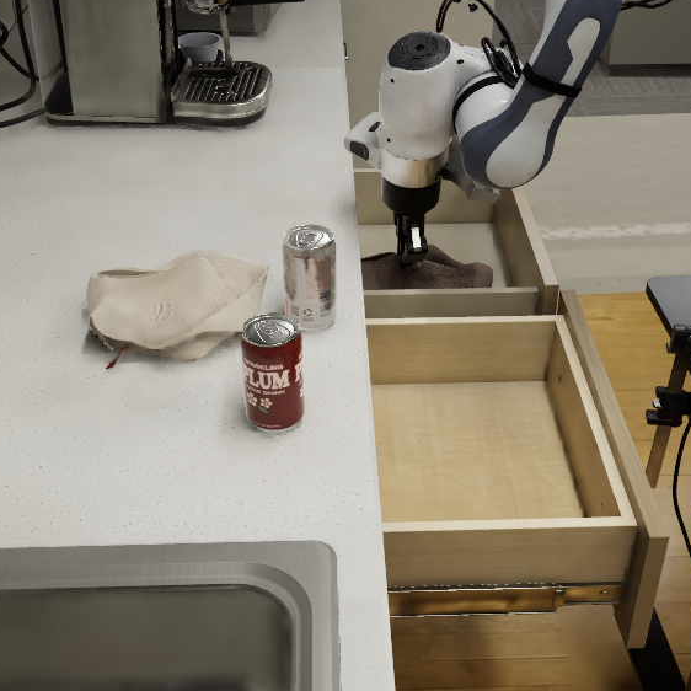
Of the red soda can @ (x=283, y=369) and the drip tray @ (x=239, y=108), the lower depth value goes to the red soda can.
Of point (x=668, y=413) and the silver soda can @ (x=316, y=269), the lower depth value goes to the silver soda can @ (x=316, y=269).
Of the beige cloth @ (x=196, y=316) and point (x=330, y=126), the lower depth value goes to the beige cloth @ (x=196, y=316).
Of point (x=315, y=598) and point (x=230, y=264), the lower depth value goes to point (x=315, y=598).
